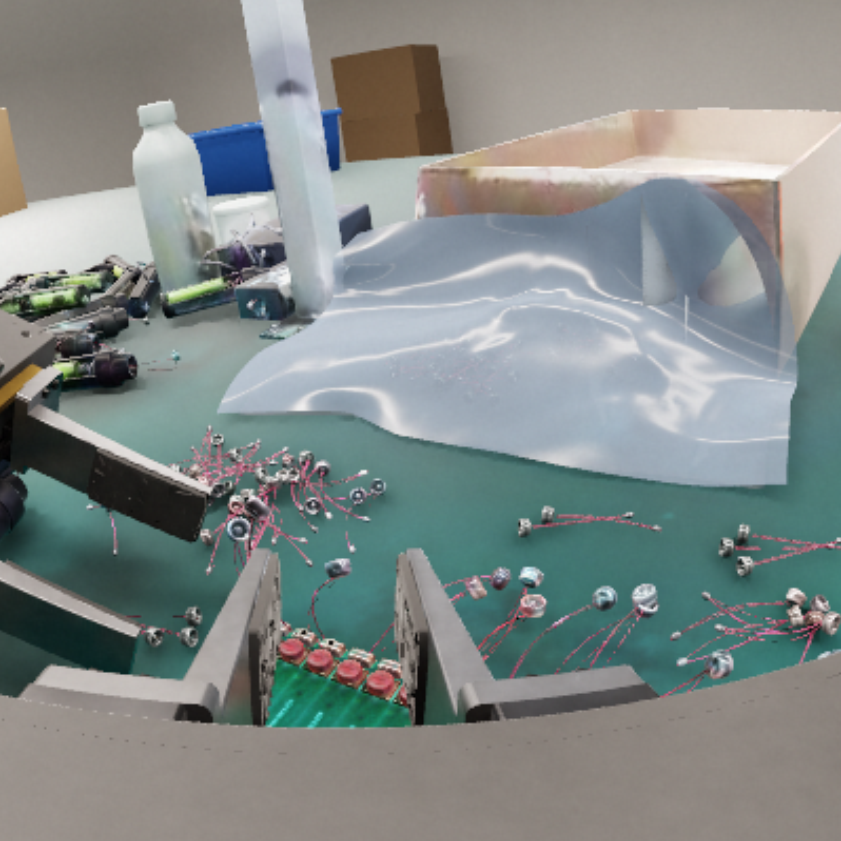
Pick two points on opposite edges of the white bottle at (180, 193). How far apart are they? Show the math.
Real size ≈ 6.2 cm
Endpoints: (139, 202), (203, 189)
Apparent size = sqrt((203 - 139)^2 + (202 - 189)^2) = 65 px
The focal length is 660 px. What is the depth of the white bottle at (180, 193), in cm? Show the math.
Depth = focal length * real size / apparent size = 660 * 6.2 / 65 = 63.0 cm
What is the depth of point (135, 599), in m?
0.24
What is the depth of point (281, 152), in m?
0.48
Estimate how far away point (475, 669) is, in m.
0.10
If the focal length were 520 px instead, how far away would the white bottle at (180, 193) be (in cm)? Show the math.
Depth = focal length * real size / apparent size = 520 * 6.2 / 65 = 49.6 cm
